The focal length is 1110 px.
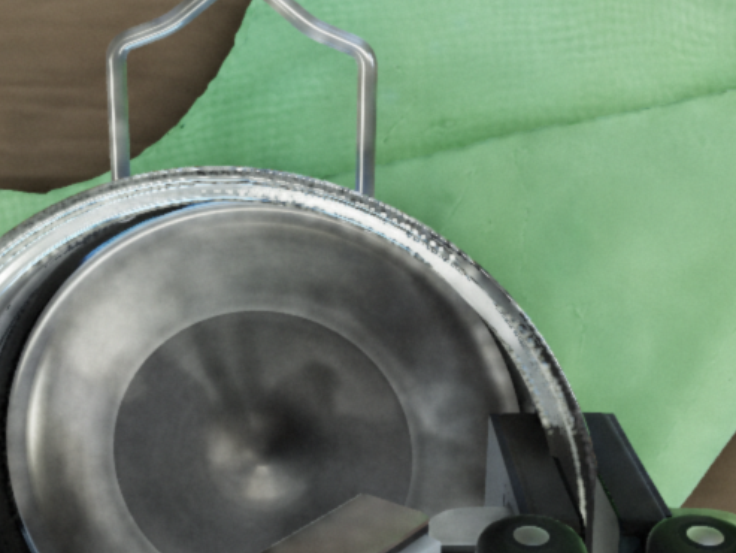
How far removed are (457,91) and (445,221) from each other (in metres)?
0.021

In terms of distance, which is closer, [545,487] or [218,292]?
[545,487]

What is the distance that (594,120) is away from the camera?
176 mm

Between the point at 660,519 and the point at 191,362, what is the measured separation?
0.253 feet

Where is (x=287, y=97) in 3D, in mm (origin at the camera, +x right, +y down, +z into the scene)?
(-13, -29, 178)

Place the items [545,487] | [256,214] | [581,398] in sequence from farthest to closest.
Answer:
[581,398] > [256,214] > [545,487]

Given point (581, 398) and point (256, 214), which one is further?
point (581, 398)

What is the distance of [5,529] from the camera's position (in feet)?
0.591

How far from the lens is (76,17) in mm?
182

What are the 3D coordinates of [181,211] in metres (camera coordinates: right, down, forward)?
(-0.029, -0.010, 0.171)

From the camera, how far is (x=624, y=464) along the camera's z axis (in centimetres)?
14.8

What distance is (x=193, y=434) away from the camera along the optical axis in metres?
0.178

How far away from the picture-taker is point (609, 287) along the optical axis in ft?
0.605

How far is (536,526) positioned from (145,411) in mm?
76

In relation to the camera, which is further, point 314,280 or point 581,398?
point 581,398

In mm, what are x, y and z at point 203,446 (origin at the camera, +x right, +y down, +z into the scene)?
(-26, 27, 178)

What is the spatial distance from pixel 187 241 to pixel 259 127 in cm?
2.2

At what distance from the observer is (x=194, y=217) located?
17.1cm

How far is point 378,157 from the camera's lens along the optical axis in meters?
0.182

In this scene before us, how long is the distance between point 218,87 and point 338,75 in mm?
19

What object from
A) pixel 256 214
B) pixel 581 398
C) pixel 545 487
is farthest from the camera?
pixel 581 398

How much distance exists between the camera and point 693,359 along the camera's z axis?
18.6 cm

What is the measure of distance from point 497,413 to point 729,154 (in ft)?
0.179
